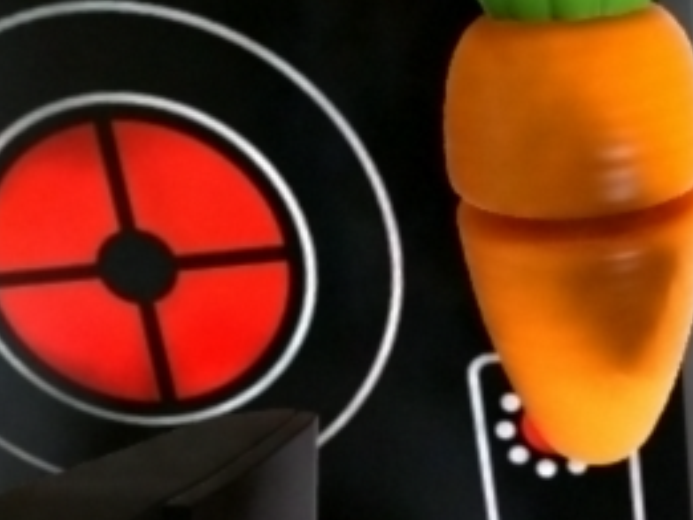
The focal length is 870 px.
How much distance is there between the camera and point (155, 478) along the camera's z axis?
8.2 centimetres

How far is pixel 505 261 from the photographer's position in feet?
0.372

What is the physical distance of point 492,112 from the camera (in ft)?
0.347

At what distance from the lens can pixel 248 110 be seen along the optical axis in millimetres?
149

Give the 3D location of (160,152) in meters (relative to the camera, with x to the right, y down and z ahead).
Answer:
(-0.029, -0.019, 0.155)

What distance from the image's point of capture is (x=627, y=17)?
0.334 ft

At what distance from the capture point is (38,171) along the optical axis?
0.162m

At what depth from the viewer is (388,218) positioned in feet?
0.495

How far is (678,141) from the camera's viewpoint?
0.103 metres

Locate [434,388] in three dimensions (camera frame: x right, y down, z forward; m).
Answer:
(0.017, 0.023, 0.161)

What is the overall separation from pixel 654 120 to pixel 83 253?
0.104 m

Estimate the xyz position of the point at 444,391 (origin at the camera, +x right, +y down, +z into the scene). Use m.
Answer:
(0.019, 0.023, 0.161)

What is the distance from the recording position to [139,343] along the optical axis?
6.70 inches
